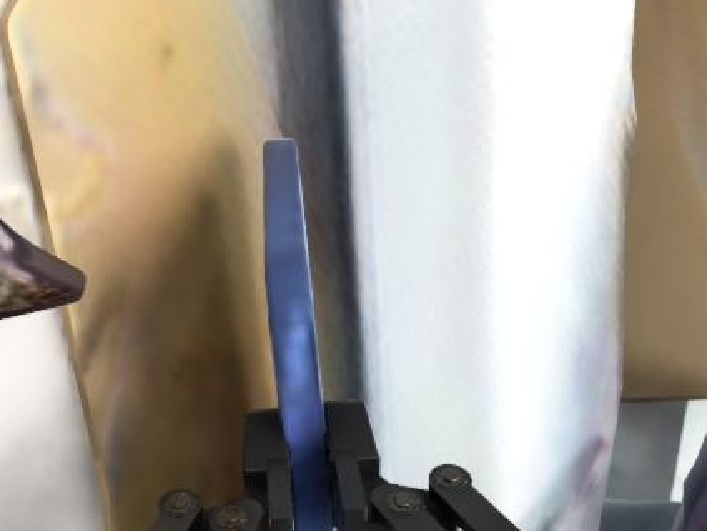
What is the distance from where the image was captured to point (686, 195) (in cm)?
54.4

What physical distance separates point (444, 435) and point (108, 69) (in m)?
0.171

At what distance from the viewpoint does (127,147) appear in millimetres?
190

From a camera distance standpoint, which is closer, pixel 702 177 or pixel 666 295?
pixel 666 295

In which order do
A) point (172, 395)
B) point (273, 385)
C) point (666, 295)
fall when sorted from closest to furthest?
point (172, 395)
point (273, 385)
point (666, 295)

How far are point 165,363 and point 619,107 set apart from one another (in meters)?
0.196

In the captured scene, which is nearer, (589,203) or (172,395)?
(172,395)

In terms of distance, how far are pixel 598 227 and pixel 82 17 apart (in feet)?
0.706

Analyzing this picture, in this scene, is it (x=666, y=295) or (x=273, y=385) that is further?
(x=666, y=295)

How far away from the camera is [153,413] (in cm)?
21.2

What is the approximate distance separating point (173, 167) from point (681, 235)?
0.398 m

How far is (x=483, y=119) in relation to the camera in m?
0.268

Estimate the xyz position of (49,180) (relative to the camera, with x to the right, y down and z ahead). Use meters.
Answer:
(-0.062, -0.017, 0.169)

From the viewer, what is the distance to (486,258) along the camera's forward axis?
0.941ft

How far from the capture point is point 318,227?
0.264m

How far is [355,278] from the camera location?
0.259 metres

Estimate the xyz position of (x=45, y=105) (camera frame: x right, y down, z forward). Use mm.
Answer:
(-62, -32, 166)

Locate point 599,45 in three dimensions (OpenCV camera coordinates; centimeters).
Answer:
(8.2, -7.4, 29.8)

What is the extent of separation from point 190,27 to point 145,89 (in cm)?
2.3

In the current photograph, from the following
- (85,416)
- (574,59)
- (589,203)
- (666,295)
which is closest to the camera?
(85,416)

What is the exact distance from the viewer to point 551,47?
0.281m

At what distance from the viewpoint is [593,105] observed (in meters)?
0.307

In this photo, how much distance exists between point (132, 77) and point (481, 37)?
114 mm
